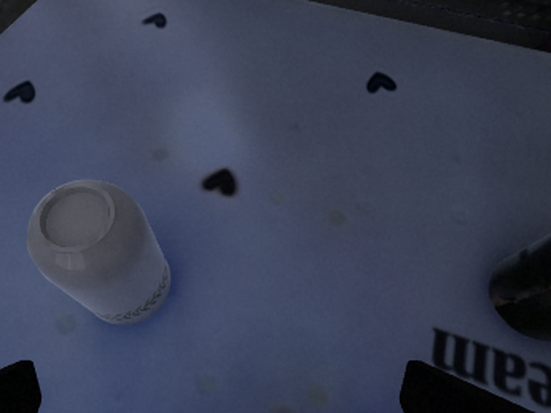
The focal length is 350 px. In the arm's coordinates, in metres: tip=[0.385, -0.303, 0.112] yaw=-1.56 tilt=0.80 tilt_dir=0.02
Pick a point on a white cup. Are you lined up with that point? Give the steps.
White cup: at (110, 267)
Spot straight below the gripper: (223, 393)
Offset right in the picture ~ -0.054 m
Offset up in the picture ~ 0.055 m
Picture right, in the arm's axes = (cos(yaw), sin(yaw)) = (cos(-1.56), sin(-1.56)) = (0.011, -1.000)
Picture up, in the arm's axes = (-sin(yaw), cos(yaw)) = (1.000, 0.011)
Move = offset right * picture right + offset up * picture up = -0.054 * (0.011, -1.000) + 0.055 * (1.000, 0.011) = (0.054, 0.055) m
Target = tip + move = (0.385, -0.303) + (0.054, 0.055) = (0.439, -0.248) m
Length of the move = sqrt(0.054**2 + 0.055**2) = 0.077 m
Lined up (within 0.02 m)? 0.077 >= 0.02, so no
